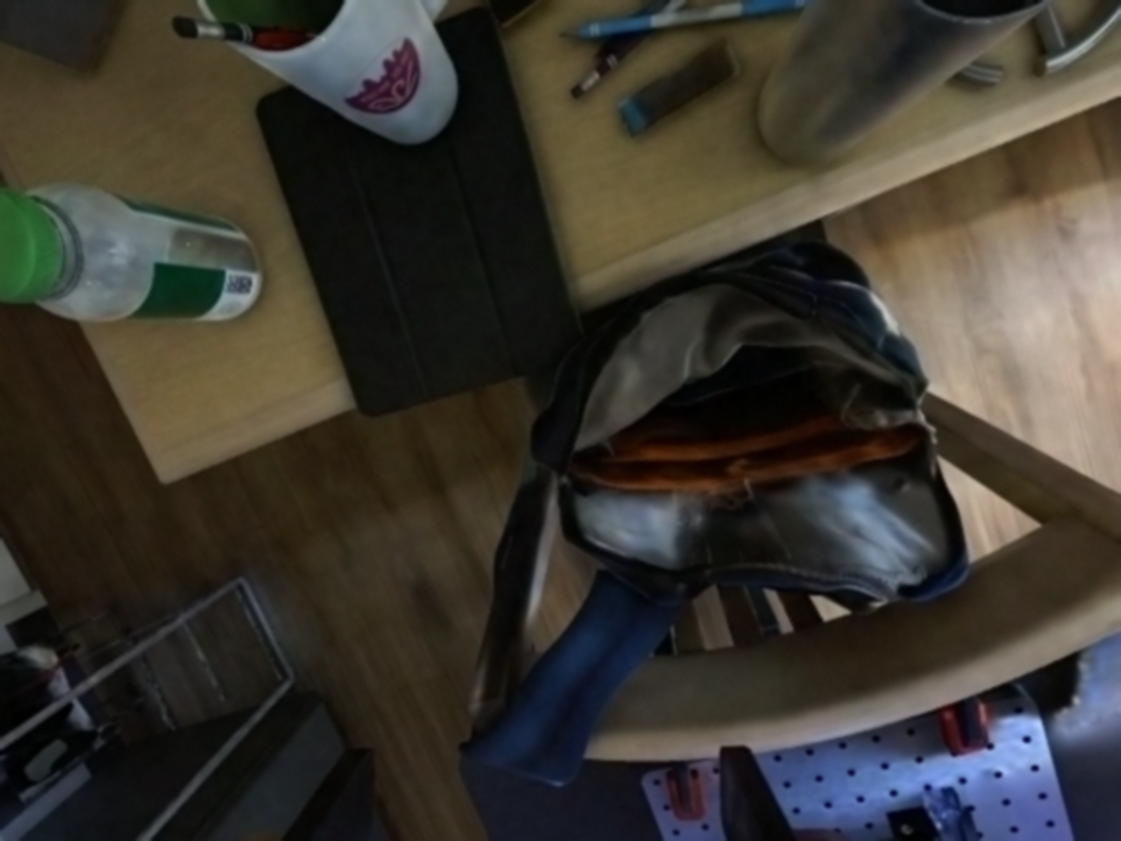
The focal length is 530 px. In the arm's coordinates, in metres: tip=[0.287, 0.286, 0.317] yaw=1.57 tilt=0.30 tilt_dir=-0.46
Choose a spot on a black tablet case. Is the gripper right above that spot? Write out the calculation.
Black tablet case: at (437, 254)
Where the gripper would land: (603, 478)
Error right in the picture ≈ -0.129 m
Error up in the picture ≈ 0.165 m
Picture right, in the arm's axes = (cos(yaw), sin(yaw)) = (cos(1.57), sin(1.57)) = (0.001, 1.000)
Picture up, in the arm's axes = (-sin(yaw), cos(yaw)) = (-1.000, 0.001)
Move = error right · picture right + error up · picture up = -0.129 · (0.001, 1.000) + 0.165 · (-1.000, 0.001) = (-0.165, -0.129) m
Target = tip + move = (0.287, 0.286) + (-0.165, -0.129) = (0.122, 0.157) m
Distance to move = √((-0.165)² + (-0.129)²) = 0.209 m
Lined up (within 0.02 m)? 0.209 ≥ 0.02, so no
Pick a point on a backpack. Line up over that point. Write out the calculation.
Backpack: at (803, 475)
Where the gripper would land: (603, 478)
Error right in the picture ≈ 0.148 m
Error up in the picture ≈ 0.004 m
Picture right, in the arm's axes = (cos(yaw), sin(yaw)) = (cos(1.57), sin(1.57)) = (0.001, 1.000)
Picture up, in the arm's axes = (-sin(yaw), cos(yaw)) = (-1.000, 0.001)
Move = error right · picture right + error up · picture up = 0.148 · (0.001, 1.000) + 0.004 · (-1.000, 0.001) = (-0.004, 0.148) m
Target = tip + move = (0.287, 0.286) + (-0.004, 0.148) = (0.283, 0.434) m
Distance to move = √((-0.004)² + 0.148²) = 0.148 m
Lined up before moving (within 0.02 m)? 0.148 ≥ 0.02, so no
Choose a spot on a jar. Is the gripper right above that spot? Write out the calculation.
Jar: at (141, 249)
Where the gripper would land: (603, 478)
Error right in the picture ≈ -0.273 m
Error up in the picture ≈ 0.158 m
Picture right, in the arm's axes = (cos(yaw), sin(yaw)) = (cos(1.57), sin(1.57)) = (0.001, 1.000)
Picture up, in the arm's axes = (-sin(yaw), cos(yaw)) = (-1.000, 0.001)
Move = error right · picture right + error up · picture up = -0.273 · (0.001, 1.000) + 0.158 · (-1.000, 0.001) = (-0.158, -0.273) m
Target = tip + move = (0.287, 0.286) + (-0.158, -0.273) = (0.129, 0.013) m
Distance to move = √((-0.158)² + (-0.273)²) = 0.315 m
Lined up (within 0.02 m)? 0.315 ≥ 0.02, so no
